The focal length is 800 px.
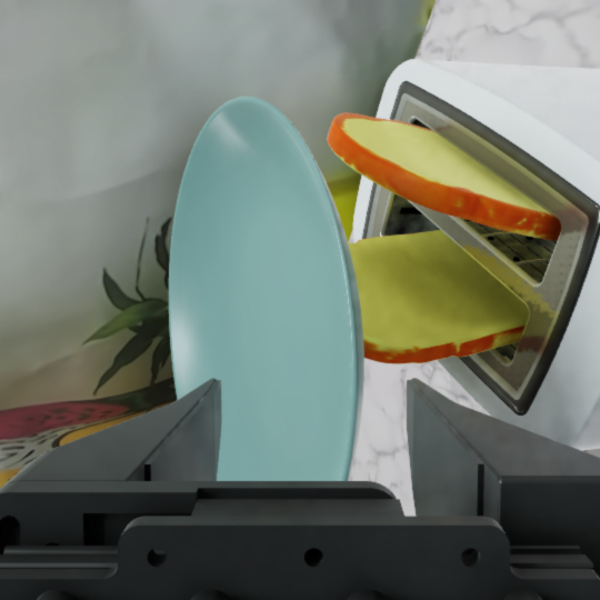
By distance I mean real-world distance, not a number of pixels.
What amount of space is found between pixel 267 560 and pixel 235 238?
261 mm

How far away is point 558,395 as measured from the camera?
13.34 inches

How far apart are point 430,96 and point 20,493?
0.344 meters

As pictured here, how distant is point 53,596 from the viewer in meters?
0.102

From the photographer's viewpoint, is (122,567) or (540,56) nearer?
(122,567)

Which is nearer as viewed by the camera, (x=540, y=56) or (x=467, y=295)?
(x=467, y=295)

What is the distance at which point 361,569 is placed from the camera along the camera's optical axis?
0.338 ft

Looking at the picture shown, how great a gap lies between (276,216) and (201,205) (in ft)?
0.195

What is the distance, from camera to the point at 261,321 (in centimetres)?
33.7

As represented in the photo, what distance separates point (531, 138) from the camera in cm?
34.7

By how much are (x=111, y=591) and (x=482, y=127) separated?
317 millimetres

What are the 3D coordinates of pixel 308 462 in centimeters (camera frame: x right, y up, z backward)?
(0.3, -6.1, -30.3)

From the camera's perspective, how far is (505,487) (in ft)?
0.394

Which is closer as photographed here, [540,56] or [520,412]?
[520,412]

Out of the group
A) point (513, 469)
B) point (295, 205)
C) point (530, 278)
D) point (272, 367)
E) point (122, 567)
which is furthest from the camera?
point (530, 278)

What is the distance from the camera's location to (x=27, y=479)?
120 millimetres

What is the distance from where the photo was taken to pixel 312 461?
0.982 feet

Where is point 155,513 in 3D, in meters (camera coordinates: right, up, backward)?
(-0.021, -0.031, -0.117)

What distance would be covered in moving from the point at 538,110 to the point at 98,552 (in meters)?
0.305

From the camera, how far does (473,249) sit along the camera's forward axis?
0.387 metres

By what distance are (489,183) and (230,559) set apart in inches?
11.15

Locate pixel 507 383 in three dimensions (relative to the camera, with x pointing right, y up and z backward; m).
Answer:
(0.095, -0.039, -0.369)

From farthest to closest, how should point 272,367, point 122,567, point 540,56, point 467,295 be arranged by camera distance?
point 540,56, point 467,295, point 272,367, point 122,567
